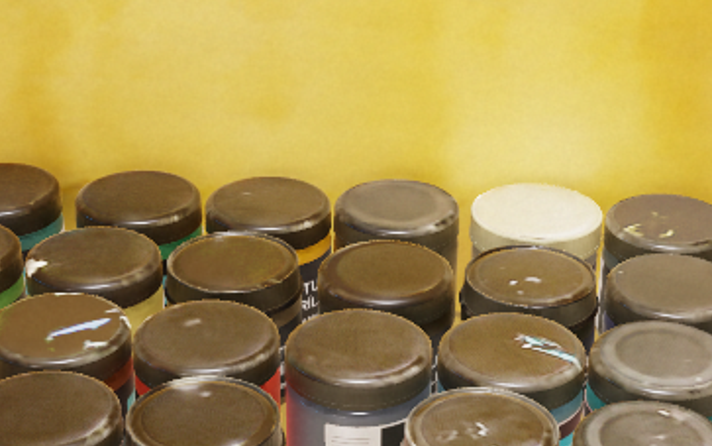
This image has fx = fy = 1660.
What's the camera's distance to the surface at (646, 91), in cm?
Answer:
90.0
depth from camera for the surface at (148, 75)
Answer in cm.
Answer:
92.5
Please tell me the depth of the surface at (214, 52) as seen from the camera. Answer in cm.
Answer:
91.5
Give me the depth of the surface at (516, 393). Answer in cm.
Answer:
73.1
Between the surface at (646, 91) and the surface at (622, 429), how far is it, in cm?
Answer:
25.5
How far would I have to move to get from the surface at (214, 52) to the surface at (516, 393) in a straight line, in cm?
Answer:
29.1
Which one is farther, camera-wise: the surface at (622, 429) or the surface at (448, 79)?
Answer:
surface at (448, 79)
